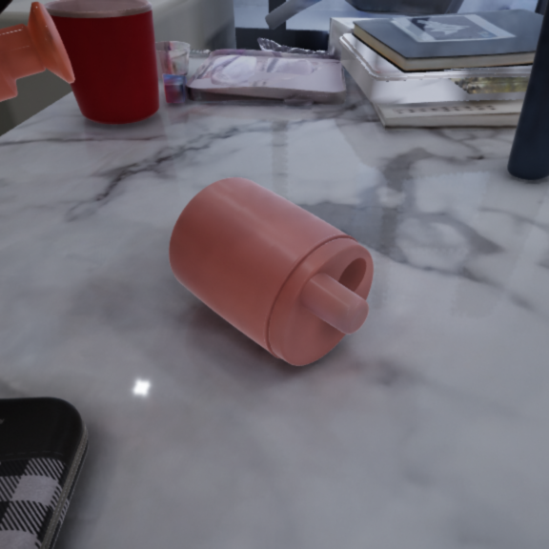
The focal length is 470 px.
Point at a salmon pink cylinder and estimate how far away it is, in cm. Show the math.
Position in the image: (222, 256)
Endpoints: (231, 324), (312, 213)
Size in the image = sqrt((312 - 231)^2 + (324 - 213)^2) = 137 px
Actual size ≈ 5.2 cm
Distance = focal length * actual size / size in the image = 470 * 5.2 / 137 = 17.8 cm
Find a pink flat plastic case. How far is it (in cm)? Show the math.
Position in the image: (257, 69)
Endpoints: (193, 74), (344, 80)
Size in the image = sqrt((344 - 193)^2 + (80 - 74)^2) = 151 px
Actual size ≈ 15.6 cm
Distance = focal length * actual size / size in the image = 470 * 15.6 / 151 = 48.6 cm
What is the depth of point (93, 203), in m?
0.29
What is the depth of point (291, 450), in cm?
15.8
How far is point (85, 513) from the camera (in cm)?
14.0
